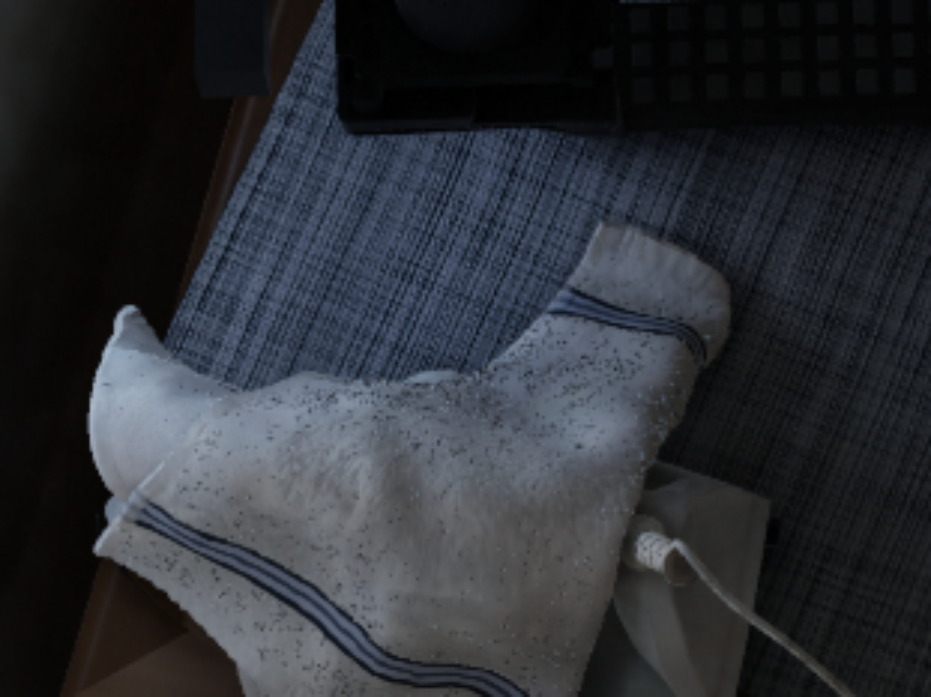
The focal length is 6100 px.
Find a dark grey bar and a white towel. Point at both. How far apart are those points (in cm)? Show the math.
Dark grey bar: at (872, 64), depth ≈ 228.1 cm
White towel: at (312, 483), depth ≈ 212.4 cm
Offset across the image ≈ 25.1 cm
Depth offset = 228.1 - 212.4 = 15.7 cm
Total distance = sqrt(offset across the image^2 + depth offset^2) = sqrt(25.1^2 + 15.7^2) = 29.6 cm
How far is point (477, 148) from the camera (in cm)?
231.4
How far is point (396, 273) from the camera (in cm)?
229.8
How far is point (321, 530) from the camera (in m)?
2.125
